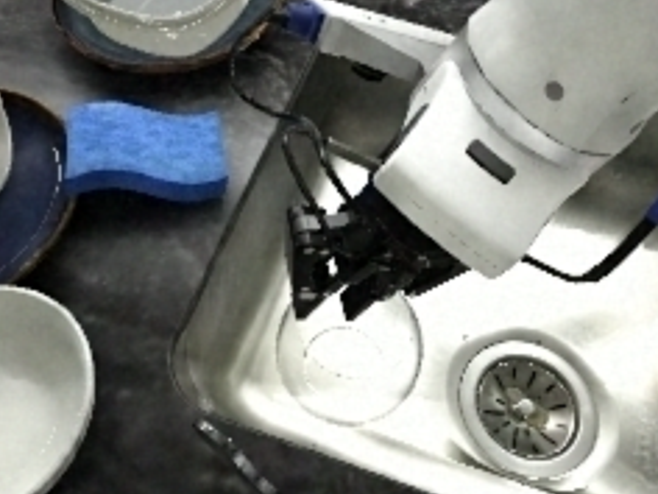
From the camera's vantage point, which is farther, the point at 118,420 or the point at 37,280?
the point at 37,280

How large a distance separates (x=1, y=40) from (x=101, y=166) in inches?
9.48

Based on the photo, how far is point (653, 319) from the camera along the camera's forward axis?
1.942ft

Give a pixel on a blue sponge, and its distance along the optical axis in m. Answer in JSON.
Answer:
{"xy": [151, 163], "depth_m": 0.434}

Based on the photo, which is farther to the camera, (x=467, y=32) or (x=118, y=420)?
(x=118, y=420)

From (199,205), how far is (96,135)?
0.299 ft

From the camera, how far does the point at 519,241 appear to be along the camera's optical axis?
0.23 m

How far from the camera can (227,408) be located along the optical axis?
0.52 m

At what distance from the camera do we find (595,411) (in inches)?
21.75

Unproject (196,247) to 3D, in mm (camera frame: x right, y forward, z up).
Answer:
(-99, 445, 1)

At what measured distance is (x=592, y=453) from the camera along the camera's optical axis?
0.54 m

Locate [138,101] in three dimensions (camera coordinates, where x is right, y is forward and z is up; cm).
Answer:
(-16.8, 51.5, 12.7)

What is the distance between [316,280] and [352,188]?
0.945ft

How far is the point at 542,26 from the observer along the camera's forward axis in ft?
0.74

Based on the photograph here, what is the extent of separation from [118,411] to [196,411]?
1.92 inches

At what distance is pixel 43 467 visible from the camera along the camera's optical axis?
354 mm

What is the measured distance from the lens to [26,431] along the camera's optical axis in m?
0.37

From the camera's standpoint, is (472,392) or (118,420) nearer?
(118,420)

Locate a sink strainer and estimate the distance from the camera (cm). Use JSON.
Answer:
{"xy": [514, 394], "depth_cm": 57.5}
